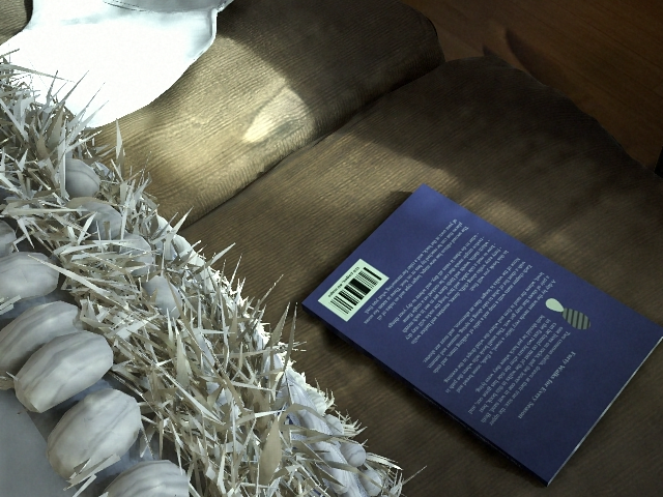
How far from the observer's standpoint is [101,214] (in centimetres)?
31.9

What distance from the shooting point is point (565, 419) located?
0.659 meters

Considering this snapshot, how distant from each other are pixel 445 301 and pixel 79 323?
48.3 centimetres

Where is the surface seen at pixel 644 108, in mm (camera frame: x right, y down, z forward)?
(513, -230, 1541)

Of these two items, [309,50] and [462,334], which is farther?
[309,50]

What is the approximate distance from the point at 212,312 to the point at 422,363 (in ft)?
1.292

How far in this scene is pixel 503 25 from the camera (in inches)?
66.15

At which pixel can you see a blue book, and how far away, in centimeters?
(529, 349), 69.4 centimeters

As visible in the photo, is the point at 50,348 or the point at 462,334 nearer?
the point at 50,348

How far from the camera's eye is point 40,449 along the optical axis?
9.84 inches

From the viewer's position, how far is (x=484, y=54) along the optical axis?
1633mm

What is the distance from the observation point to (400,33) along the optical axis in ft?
3.101

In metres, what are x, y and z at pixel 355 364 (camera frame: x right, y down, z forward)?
(0.018, 0.088, 0.713)

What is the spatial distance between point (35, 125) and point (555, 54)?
1.417 metres

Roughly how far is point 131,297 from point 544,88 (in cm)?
67.4

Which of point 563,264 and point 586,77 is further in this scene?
point 586,77

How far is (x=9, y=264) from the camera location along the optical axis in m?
0.278

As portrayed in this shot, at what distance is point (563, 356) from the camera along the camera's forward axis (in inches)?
27.08
